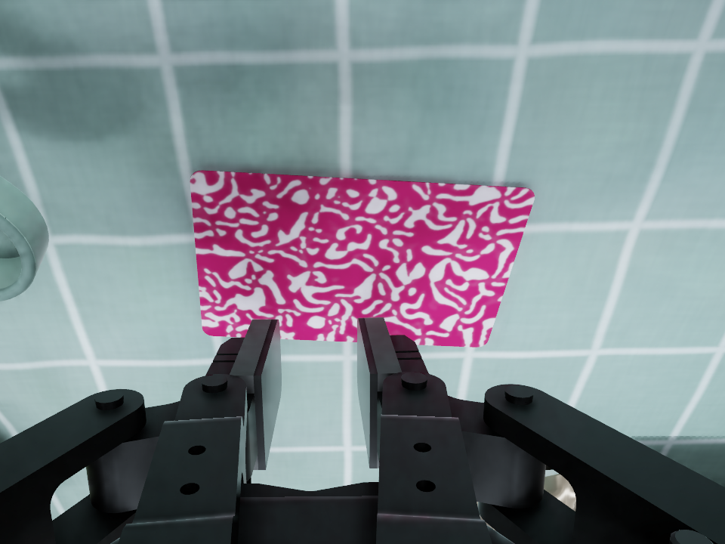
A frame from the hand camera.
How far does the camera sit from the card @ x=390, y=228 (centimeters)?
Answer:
15.8 cm
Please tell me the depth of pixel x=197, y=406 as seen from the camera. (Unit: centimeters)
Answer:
10.7 cm
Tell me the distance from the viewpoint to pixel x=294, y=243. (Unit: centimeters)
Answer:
15.9 cm
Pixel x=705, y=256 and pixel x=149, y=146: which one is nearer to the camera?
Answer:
Pixel x=149, y=146
